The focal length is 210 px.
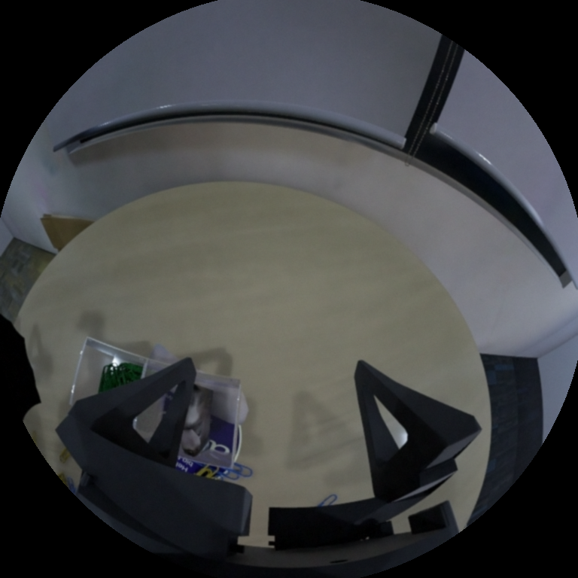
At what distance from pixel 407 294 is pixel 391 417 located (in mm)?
184

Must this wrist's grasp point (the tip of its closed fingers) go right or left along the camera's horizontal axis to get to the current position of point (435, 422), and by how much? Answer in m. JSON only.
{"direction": "right", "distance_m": 0.056}

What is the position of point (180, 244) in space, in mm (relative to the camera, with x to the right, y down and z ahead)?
(-163, -67, 273)

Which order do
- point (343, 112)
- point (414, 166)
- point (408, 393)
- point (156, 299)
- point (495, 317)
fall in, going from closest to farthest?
point (408, 393)
point (156, 299)
point (343, 112)
point (414, 166)
point (495, 317)

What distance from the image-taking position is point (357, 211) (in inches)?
17.90

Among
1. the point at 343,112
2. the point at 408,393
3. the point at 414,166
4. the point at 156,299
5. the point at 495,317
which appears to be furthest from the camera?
the point at 495,317

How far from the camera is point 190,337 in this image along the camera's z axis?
0.668 feet

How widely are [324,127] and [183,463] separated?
599 mm

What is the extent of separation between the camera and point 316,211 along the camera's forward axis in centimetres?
36.1

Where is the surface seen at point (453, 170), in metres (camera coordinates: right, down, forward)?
(0.417, -0.301, 0.338)

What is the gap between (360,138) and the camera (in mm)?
351

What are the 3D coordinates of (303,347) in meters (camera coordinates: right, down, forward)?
(0.016, 0.064, 0.218)

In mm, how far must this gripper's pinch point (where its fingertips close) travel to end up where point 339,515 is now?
87

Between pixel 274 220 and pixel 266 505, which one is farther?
pixel 274 220

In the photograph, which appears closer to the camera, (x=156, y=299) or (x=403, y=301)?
(x=156, y=299)

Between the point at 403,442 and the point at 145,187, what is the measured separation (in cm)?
80.8

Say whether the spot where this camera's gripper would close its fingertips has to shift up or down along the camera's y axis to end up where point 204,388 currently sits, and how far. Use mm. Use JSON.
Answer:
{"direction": "down", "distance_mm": 39}

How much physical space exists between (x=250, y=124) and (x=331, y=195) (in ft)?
0.791

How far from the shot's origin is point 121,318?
19.6cm

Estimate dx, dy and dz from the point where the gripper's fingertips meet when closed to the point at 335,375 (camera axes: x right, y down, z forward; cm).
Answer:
(6.0, 4.7, 9.2)

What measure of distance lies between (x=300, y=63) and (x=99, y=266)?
458 millimetres

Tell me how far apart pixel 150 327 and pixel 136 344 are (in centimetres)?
2.7

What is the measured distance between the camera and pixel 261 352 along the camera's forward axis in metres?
0.208

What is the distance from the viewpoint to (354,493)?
0.130m

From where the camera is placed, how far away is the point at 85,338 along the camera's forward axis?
169 mm

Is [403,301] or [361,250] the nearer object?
[403,301]

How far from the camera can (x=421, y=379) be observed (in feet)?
0.689
